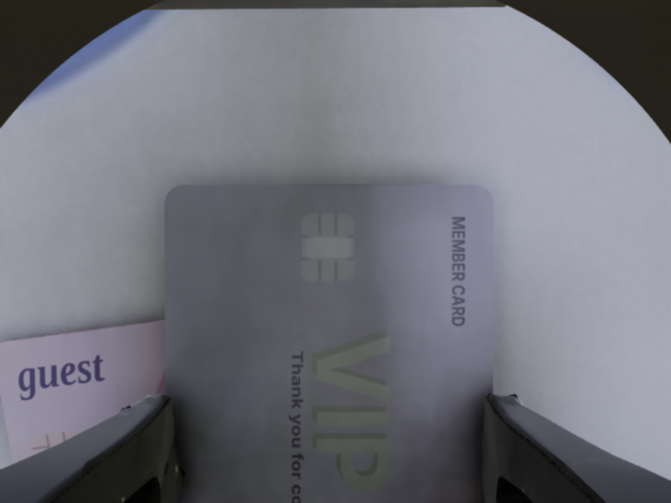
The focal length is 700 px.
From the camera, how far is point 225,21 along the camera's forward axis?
15.0 cm

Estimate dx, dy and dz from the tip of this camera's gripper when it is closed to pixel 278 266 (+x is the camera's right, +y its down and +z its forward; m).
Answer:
(-0.008, -0.027, 0.000)

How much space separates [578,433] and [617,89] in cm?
7.9

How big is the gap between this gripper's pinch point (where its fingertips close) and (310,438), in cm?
0.4

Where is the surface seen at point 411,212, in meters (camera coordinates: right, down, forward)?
(0.013, -0.006, 0.115)

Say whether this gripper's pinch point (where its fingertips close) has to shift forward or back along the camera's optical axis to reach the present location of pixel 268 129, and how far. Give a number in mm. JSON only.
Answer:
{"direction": "forward", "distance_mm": 37}

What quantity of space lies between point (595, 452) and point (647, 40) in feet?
0.251

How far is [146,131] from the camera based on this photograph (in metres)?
0.152

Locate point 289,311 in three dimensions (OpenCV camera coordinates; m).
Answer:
(-0.008, 0.010, 0.115)

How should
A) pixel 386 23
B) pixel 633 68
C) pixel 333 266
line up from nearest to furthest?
pixel 633 68 → pixel 333 266 → pixel 386 23

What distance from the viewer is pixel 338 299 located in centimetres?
11.5

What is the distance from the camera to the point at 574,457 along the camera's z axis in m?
0.081

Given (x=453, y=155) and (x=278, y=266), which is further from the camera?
(x=453, y=155)

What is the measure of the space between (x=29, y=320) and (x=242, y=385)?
0.219 feet

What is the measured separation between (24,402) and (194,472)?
2.39 inches

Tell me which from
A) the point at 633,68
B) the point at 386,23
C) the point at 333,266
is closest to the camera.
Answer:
the point at 633,68

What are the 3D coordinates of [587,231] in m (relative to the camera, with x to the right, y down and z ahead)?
(0.057, -0.004, 0.157)

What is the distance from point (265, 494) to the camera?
0.380ft

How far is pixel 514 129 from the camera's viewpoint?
0.504 ft

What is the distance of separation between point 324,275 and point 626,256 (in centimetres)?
8.0

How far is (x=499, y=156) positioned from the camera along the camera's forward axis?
0.154 metres

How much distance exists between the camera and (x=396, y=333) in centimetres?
11.5

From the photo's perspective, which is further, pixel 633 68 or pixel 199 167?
pixel 199 167

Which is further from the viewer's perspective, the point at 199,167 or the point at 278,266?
the point at 199,167

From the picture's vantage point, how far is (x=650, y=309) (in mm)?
159

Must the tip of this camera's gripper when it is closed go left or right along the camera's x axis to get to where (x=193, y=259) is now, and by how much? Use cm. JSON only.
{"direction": "left", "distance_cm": 2.2}

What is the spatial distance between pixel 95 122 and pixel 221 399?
7.2 cm
